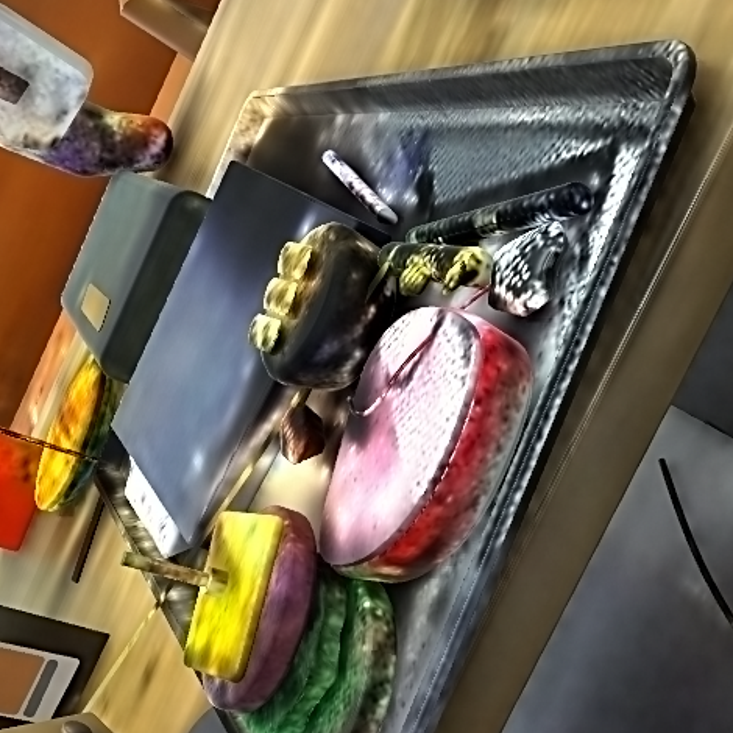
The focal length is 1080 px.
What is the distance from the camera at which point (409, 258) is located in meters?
0.488

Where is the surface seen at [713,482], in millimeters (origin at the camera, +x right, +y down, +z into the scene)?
(367, 123, 1147)

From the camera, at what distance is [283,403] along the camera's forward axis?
58.1 cm

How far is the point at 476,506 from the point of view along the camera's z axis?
1.310 ft

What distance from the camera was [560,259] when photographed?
1.351 feet

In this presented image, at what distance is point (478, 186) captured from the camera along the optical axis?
502mm

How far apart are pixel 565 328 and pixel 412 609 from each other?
0.413 ft

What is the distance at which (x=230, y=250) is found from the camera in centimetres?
68.2

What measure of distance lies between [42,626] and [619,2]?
530 millimetres

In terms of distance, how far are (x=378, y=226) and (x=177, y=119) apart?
24.22 inches

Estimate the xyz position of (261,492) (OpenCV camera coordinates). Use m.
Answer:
(-0.058, 0.069, 0.599)

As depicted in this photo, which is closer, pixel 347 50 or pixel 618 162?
pixel 618 162

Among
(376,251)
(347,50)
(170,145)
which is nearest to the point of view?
(376,251)

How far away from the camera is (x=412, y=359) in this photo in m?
0.426

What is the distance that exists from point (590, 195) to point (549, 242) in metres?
0.024

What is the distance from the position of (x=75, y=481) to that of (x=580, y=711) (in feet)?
2.053

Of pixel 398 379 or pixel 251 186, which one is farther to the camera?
pixel 251 186

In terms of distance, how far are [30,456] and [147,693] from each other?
46.1cm

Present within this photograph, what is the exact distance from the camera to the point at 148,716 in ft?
2.081

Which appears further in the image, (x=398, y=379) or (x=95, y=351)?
(x=95, y=351)

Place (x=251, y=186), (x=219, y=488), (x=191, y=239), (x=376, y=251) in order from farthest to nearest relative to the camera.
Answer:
(x=191, y=239) > (x=251, y=186) > (x=219, y=488) > (x=376, y=251)

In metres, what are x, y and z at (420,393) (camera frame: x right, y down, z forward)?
(0.020, 0.010, 0.411)

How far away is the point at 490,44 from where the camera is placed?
0.547m
